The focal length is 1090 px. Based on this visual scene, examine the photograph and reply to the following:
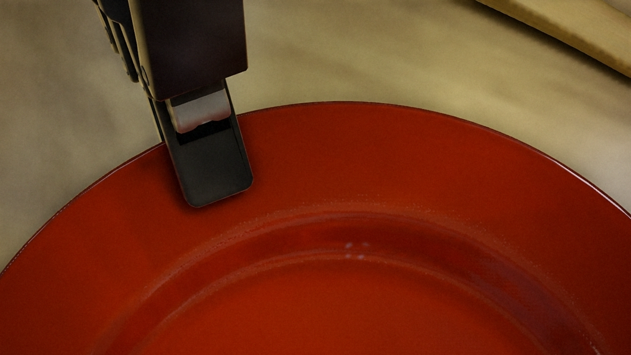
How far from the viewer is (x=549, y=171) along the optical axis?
34.9 centimetres

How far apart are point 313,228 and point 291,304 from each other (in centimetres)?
2.6

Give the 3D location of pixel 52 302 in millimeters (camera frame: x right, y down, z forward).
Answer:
(-78, 37, 325)

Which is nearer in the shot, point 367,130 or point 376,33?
point 367,130

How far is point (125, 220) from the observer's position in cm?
33.3

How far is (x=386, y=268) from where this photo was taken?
1.173 ft

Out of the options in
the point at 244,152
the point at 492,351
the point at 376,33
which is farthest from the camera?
the point at 376,33

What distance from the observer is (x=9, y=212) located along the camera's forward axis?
14.25 inches

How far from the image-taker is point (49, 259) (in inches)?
12.81

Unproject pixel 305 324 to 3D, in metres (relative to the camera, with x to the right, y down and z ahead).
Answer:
(-0.003, 0.047, 0.350)

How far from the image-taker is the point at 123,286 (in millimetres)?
332

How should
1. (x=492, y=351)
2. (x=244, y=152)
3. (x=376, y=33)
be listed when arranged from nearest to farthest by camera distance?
(x=244, y=152), (x=492, y=351), (x=376, y=33)

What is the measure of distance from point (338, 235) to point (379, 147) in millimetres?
32

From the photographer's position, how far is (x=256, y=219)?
344 mm

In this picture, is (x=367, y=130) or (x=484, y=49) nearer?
(x=367, y=130)

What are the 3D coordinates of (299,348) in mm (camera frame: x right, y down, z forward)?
(-5, 55, 348)

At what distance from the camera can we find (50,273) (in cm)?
32.5

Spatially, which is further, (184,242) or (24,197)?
(24,197)

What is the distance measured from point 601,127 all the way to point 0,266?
0.214m

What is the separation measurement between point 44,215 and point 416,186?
0.124 meters

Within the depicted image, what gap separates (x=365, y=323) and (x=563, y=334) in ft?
0.210

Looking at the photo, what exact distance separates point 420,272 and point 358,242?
0.076 ft

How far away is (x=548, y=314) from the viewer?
35.1cm
